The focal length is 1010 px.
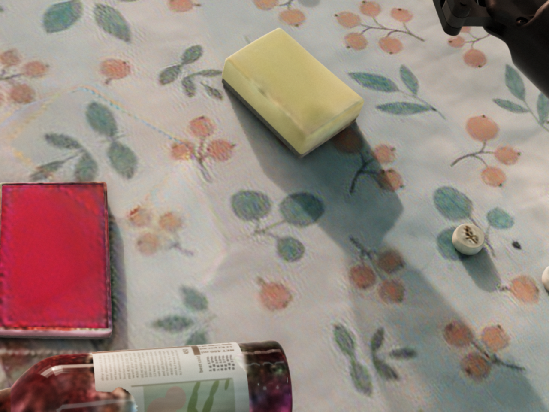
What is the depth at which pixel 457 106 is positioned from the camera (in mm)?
869

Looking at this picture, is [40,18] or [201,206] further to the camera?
[40,18]

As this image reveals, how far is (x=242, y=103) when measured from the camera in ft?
2.72

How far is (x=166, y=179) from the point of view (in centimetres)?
77.0

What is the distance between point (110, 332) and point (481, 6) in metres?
0.33

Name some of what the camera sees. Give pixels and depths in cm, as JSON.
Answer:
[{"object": "yellow sponge", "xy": [321, 111], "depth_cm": 79.7}, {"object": "red flat box", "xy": [38, 337], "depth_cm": 67.3}]

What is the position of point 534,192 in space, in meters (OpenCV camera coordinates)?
(0.214, -0.011, 0.829)

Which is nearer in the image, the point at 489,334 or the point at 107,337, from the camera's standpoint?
the point at 107,337

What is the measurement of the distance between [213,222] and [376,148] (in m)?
0.16

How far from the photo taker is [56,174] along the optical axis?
0.75 meters

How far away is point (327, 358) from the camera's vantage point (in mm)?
707

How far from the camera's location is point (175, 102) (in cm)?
81.5

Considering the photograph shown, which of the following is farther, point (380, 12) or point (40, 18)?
point (380, 12)

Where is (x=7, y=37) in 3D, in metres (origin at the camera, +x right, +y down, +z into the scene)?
(-0.218, -0.137, 0.821)

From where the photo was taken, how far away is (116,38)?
842mm

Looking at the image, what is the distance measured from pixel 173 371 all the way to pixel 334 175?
254 mm

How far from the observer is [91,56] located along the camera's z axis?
82.6cm

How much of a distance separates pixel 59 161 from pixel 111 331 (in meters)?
0.15
